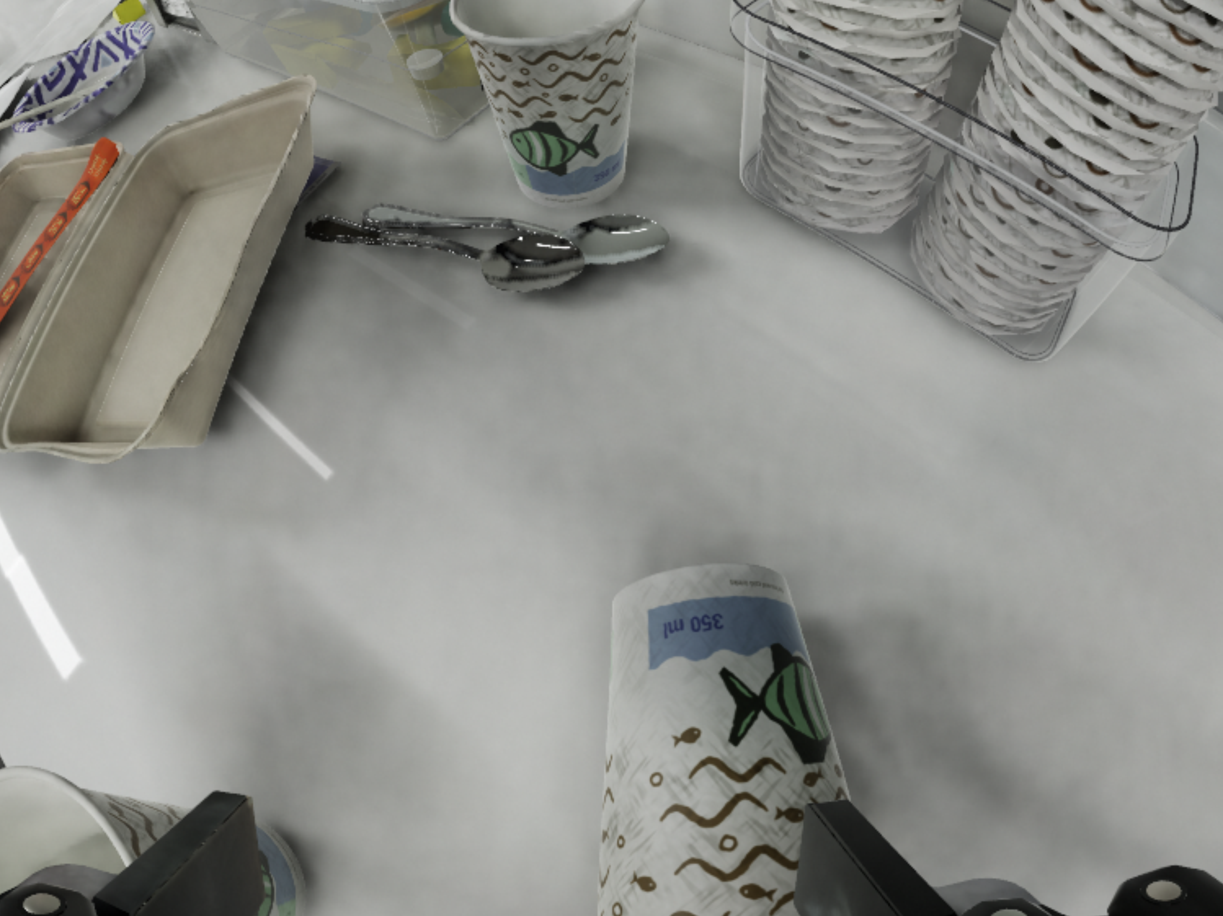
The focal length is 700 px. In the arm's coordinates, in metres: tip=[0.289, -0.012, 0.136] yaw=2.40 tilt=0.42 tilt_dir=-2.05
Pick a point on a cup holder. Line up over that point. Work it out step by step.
Cup holder: at (995, 217)
Spot straight below the gripper: (586, 788)
Gap right in the picture ~ 0.176 m
Gap up in the picture ~ 0.193 m
Picture right, in the arm's axes = (cos(yaw), sin(yaw)) = (cos(2.40), sin(2.40)) = (-0.737, 0.675)
Picture up, in the arm's axes = (-sin(yaw), cos(yaw)) = (-0.675, -0.737)
Move = gap right * picture right + gap up * picture up = 0.176 * (-0.737, 0.675) + 0.193 * (-0.675, -0.737) = (-0.260, -0.023) m
Target = tip + move = (0.289, -0.012) + (-0.260, -0.023) = (0.029, -0.035) m
Distance to move = sqrt((-0.260)**2 + (-0.023)**2) = 0.261 m
Lined up before moving (within 0.02 m)? 0.261 >= 0.02, so no
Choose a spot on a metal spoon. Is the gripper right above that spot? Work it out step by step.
Metal spoon: at (608, 231)
Spot straight below the gripper: (586, 788)
Gap right in the picture ~ 0.017 m
Gap up in the picture ~ 0.253 m
Picture right, in the arm's axes = (cos(yaw), sin(yaw)) = (cos(2.40), sin(2.40)) = (-0.737, 0.675)
Picture up, in the arm's axes = (-sin(yaw), cos(yaw)) = (-0.675, -0.737)
Move = gap right * picture right + gap up * picture up = 0.017 * (-0.737, 0.675) + 0.253 * (-0.675, -0.737) = (-0.183, -0.175) m
Target = tip + move = (0.289, -0.012) + (-0.183, -0.175) = (0.106, -0.187) m
Distance to move = sqrt((-0.183)**2 + (-0.175)**2) = 0.253 m
Lined up (within 0.02 m)? 0.253 >= 0.02, so no
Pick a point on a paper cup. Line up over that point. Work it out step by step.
Paper cup: at (722, 885)
Spot straight below the gripper: (586, 788)
Gap right in the picture ~ 0.039 m
Gap up in the picture ~ -0.023 m
Picture right, in the arm's axes = (cos(yaw), sin(yaw)) = (cos(2.40), sin(2.40)) = (-0.737, 0.675)
Picture up, in the arm's axes = (-sin(yaw), cos(yaw)) = (-0.675, -0.737)
Move = gap right * picture right + gap up * picture up = 0.039 * (-0.737, 0.675) + (-0.023) * (-0.675, -0.737) = (-0.013, 0.043) m
Target = tip + move = (0.289, -0.012) + (-0.013, 0.043) = (0.276, 0.031) m
Distance to move = sqrt((-0.013)**2 + 0.043**2) = 0.045 m
Lined up before moving (within 0.02 m)? 0.045 >= 0.02, so no
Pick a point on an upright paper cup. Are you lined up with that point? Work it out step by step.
Upright paper cup: at (521, 23)
Spot straight below the gripper: (586, 788)
Gap right in the picture ~ -0.018 m
Gap up in the picture ~ 0.337 m
Picture right, in the arm's axes = (cos(yaw), sin(yaw)) = (cos(2.40), sin(2.40)) = (-0.737, 0.675)
Picture up, in the arm's axes = (-sin(yaw), cos(yaw)) = (-0.675, -0.737)
Move = gap right * picture right + gap up * picture up = -0.018 * (-0.737, 0.675) + 0.337 * (-0.675, -0.737) = (-0.214, -0.261) m
Target = tip + move = (0.289, -0.012) + (-0.214, -0.261) = (0.075, -0.273) m
Distance to move = sqrt((-0.214)**2 + (-0.261)**2) = 0.338 m
Lined up (within 0.02 m)? 0.338 >= 0.02, so no
